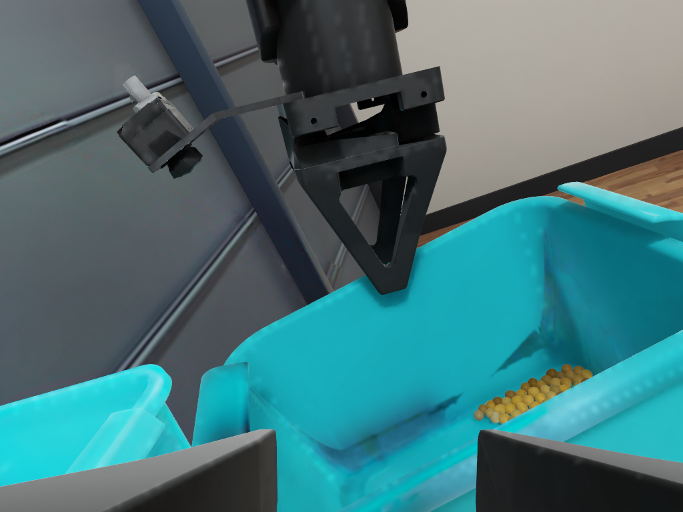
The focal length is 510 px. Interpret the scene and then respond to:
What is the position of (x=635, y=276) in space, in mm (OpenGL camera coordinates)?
(119, -8, -206)

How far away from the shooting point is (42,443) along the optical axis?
0.34m

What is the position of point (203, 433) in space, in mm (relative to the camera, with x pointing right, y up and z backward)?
(-52, -67, -190)

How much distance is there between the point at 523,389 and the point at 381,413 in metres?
0.08

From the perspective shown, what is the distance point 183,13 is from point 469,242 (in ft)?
2.95

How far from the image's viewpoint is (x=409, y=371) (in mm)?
284

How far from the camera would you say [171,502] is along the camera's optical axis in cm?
3.5

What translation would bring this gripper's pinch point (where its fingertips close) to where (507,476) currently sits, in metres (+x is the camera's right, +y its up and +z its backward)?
(0.016, 0.006, 0.015)

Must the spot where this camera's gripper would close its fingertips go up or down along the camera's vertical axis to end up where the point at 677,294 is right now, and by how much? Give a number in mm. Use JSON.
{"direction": "up", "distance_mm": 20}

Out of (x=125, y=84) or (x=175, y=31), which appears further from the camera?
(x=175, y=31)

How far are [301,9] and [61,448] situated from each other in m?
0.31

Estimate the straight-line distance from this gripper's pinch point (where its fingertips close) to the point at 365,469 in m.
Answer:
0.23

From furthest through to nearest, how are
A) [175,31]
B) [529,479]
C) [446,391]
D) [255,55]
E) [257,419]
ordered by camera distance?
[255,55] → [175,31] → [446,391] → [257,419] → [529,479]

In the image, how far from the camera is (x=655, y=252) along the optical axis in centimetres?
18.8

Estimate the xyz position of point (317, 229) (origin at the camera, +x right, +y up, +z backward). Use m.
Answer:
(-0.068, 0.075, -1.408)

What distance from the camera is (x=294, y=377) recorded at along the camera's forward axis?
27.5cm

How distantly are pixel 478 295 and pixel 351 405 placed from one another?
0.09 meters

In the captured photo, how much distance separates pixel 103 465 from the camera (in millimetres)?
223

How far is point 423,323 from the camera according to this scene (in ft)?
0.91

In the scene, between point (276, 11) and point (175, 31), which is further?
point (175, 31)

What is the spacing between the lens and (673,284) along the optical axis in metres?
0.18

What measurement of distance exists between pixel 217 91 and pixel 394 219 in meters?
0.82

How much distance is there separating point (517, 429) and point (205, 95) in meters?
0.99

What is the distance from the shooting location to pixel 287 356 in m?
0.27

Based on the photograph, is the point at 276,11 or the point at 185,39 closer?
the point at 276,11

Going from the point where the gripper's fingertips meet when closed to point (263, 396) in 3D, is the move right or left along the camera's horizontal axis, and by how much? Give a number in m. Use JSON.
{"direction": "left", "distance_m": 0.046}

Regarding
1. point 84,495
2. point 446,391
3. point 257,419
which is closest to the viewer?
point 84,495
